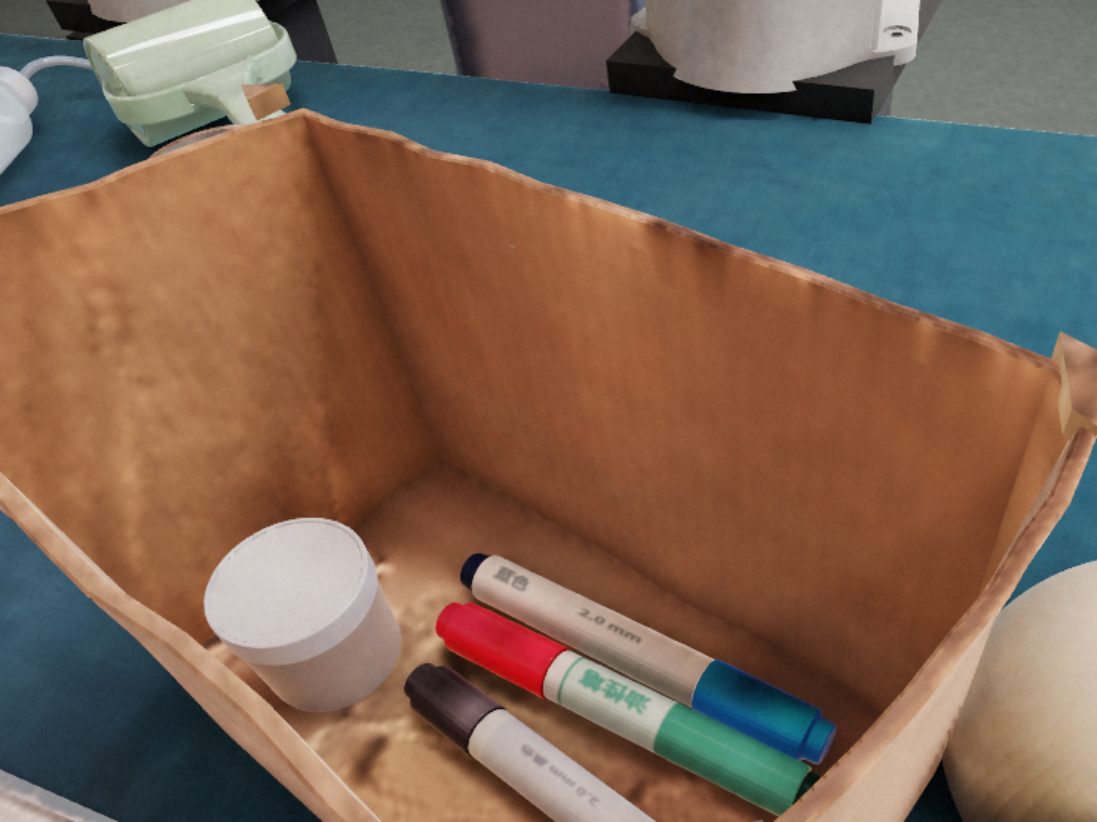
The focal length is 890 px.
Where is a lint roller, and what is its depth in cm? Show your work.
Pixel: (140, 74)
Opposite edges: (108, 101), (289, 37)
Apparent size = sqrt((289 - 108)^2 + (101 - 37)^2) = 192 px
Physical size ≈ 11.5 cm
Depth = focal length * physical size / apparent size = 890 * 11.5 / 192 = 53.3 cm
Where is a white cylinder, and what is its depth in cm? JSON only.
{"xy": [325, 687], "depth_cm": 28.2}
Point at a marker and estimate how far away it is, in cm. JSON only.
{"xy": [644, 655], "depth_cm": 28.0}
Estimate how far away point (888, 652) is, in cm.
25.3
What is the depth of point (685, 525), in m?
0.277
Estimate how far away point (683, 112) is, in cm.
54.9
